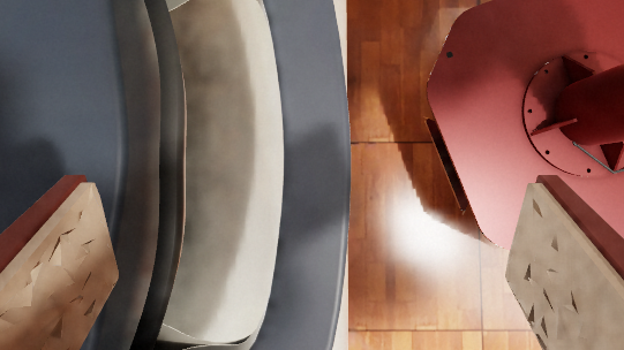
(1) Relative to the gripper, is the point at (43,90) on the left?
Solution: yes
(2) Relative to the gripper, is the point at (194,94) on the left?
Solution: yes
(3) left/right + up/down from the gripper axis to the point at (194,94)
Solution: The alignment correction needed for the point at (194,94) in the tool frame is 2.2 in to the left and 0.9 in down.
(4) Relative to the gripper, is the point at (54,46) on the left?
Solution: yes
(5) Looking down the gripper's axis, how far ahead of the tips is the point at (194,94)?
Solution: Estimated 5.1 in.
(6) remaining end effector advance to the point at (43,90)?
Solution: 1.6 in in the pointing direction.
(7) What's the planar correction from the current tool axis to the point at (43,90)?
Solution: Go 2.7 in to the left and 0.5 in up.
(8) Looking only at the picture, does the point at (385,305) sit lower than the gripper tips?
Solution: Yes.
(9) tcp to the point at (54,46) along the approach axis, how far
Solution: 1.9 in.
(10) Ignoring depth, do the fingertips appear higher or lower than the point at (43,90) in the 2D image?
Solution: The fingertips are lower in the 2D image.
